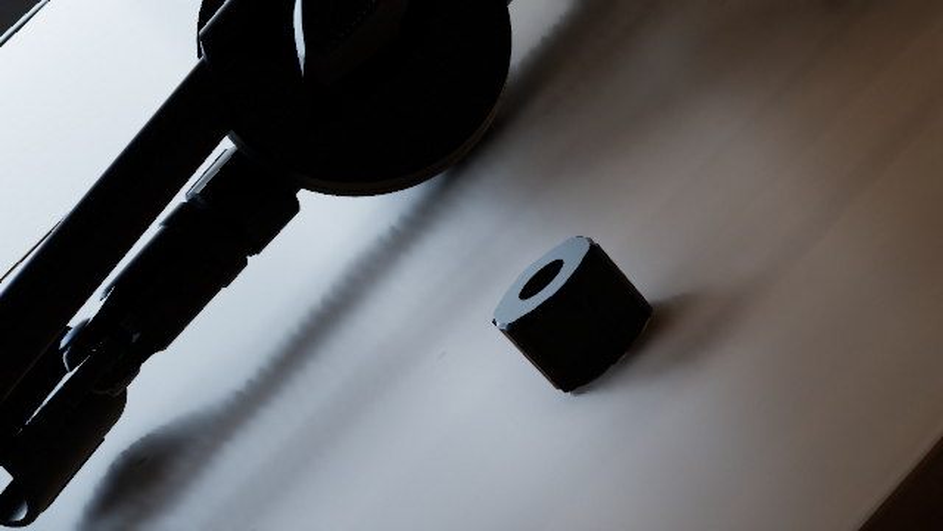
### the small black nut at (x=565, y=334) broader than 0.9 cm
(Y/N)
Y

### Let me check the distance from the small black nut at (x=565, y=334) to the black stand at (x=342, y=71). Use a full sentence.
The black stand at (x=342, y=71) lies at a distance from the small black nut at (x=565, y=334) of about 15.3 cm.

### Okay, the black stand at (x=342, y=71) versus the small black nut at (x=565, y=334): which one's closer to the camera? Use a full sentence.
Comparing how far the black stand at (x=342, y=71) and the small black nut at (x=565, y=334) are from the camera, the nearer is the small black nut.

